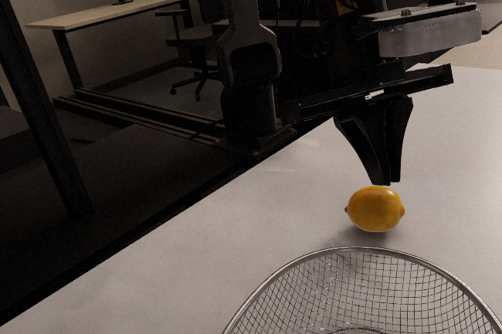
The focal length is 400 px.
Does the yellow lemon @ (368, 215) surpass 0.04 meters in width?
Yes
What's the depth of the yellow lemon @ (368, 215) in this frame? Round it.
0.48 meters
